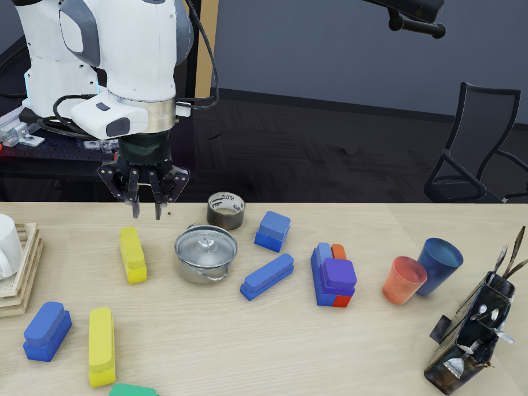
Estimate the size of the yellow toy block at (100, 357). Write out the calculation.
True size ≈ 10.8 cm
Edges: (99, 308), (102, 385)
Size in the image = sqrt((102 - 99)^2 + (385 - 308)^2) = 77 px
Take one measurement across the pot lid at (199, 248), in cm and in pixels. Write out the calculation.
True size ≈ 12.0 cm
Edges: (174, 248), (237, 248)
Size in the image = 237 - 174 = 63 px
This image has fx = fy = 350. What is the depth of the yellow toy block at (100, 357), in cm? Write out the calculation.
Depth = focal length * true size / size in the image = 350 * 10.8 / 77 = 49.1 cm
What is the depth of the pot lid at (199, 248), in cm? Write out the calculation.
Depth = focal length * true size / size in the image = 350 * 12.0 / 63 = 66.7 cm
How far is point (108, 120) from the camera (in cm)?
43.2
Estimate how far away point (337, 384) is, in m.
0.587
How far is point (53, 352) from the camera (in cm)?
51.7
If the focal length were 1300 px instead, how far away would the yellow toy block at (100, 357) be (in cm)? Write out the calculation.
Depth = focal length * true size / size in the image = 1300 * 10.8 / 77 = 182.3 cm
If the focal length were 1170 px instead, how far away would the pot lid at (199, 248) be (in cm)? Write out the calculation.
Depth = focal length * true size / size in the image = 1170 * 12.0 / 63 = 222.9 cm
